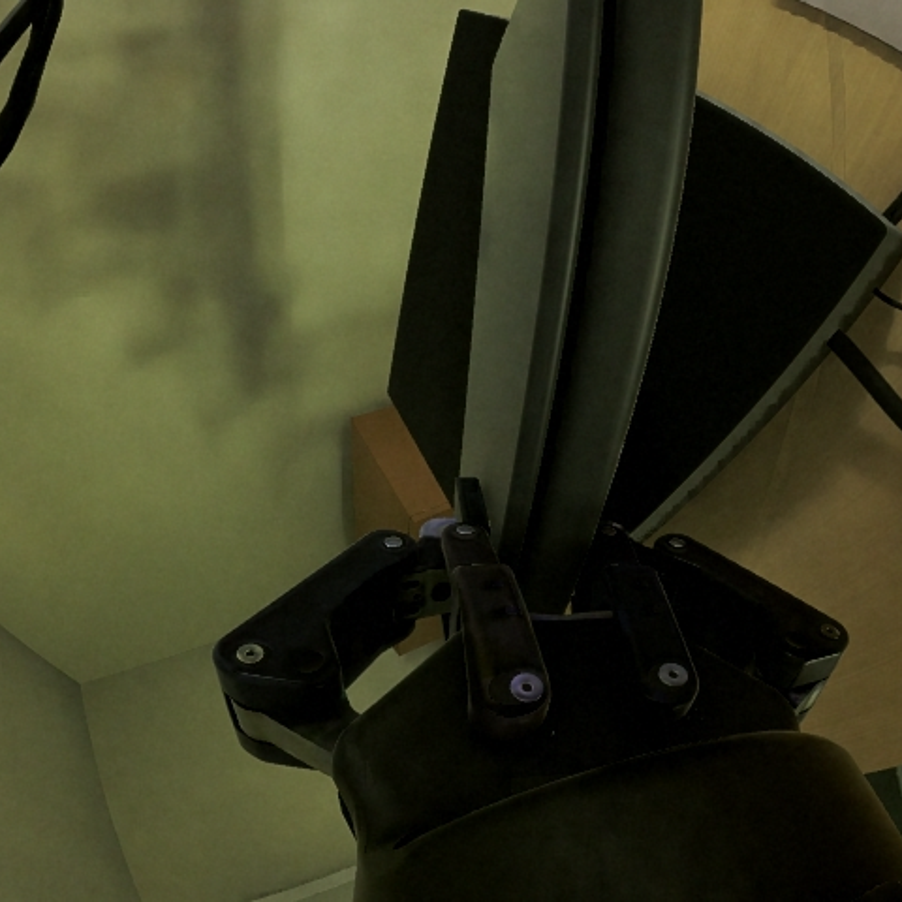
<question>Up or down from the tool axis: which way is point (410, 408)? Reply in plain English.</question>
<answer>For pointing at point (410, 408), the required vertical shift in the tool frame is down.</answer>
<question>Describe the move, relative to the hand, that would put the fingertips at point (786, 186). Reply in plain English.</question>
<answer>The displacement from the fingertips to point (786, 186) in the end-effector frame is 12.5 centimeters to the right, 13.1 centimeters up and 2.8 centimeters forward.</answer>
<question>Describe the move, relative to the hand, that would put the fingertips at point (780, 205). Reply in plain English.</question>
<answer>The displacement from the fingertips to point (780, 205) in the end-effector frame is 12.5 centimeters to the right, 12.3 centimeters up and 3.1 centimeters forward.</answer>
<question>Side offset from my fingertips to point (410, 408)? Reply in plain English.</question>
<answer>For the fingers to line up with point (410, 408), the hand should shift 5.8 centimeters to the left.</answer>
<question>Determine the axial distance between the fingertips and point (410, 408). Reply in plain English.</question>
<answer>Measured along the approach axis, the fingertips are short of point (410, 408) by 42.9 centimeters.</answer>
